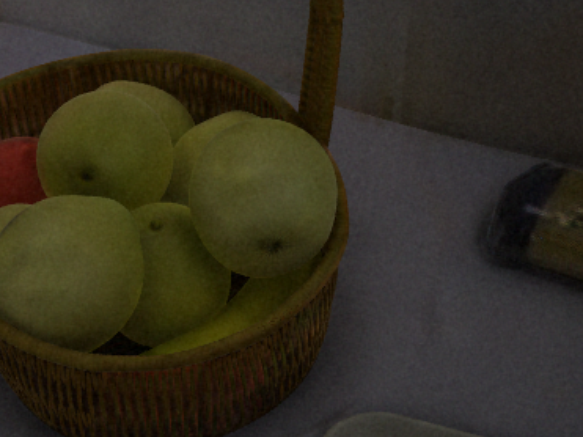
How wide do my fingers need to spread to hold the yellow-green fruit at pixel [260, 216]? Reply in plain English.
I'd put it at 72 mm.
